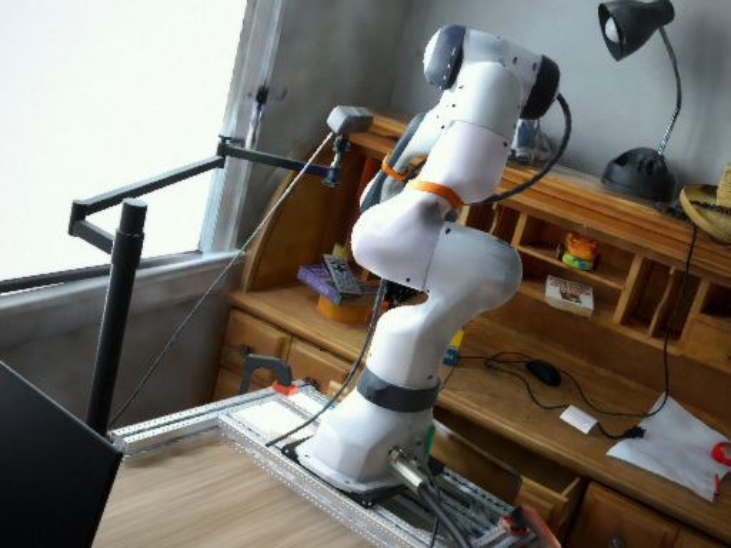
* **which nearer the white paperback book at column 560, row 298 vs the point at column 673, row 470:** the point at column 673, row 470
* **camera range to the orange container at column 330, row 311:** 2.14 metres
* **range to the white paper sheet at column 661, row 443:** 1.91 metres
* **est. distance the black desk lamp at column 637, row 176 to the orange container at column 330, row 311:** 0.73 metres
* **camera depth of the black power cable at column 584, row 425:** 1.89 metres
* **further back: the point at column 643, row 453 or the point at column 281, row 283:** the point at column 281, row 283
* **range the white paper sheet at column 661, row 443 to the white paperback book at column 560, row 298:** 0.37 metres
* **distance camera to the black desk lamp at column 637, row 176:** 2.08 metres
